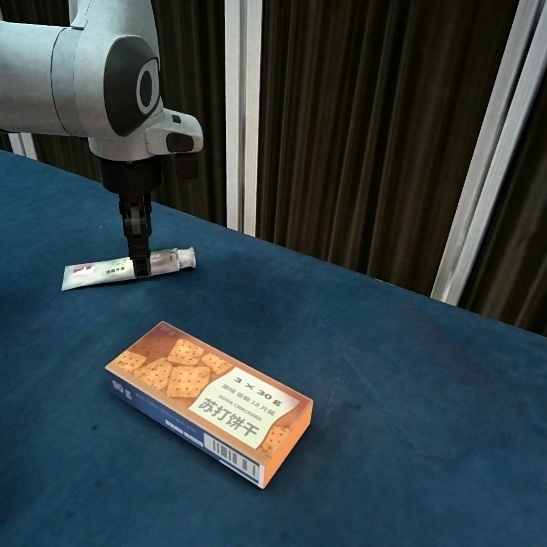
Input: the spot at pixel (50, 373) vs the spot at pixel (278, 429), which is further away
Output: the spot at pixel (50, 373)
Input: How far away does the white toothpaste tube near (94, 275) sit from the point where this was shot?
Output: 692mm
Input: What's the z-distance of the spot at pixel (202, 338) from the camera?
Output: 624mm
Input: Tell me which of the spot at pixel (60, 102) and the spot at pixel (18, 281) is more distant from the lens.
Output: the spot at pixel (18, 281)
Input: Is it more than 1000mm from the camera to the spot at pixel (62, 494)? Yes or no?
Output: no
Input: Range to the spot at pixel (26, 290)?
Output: 677mm
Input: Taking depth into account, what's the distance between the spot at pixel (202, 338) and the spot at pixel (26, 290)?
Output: 254mm
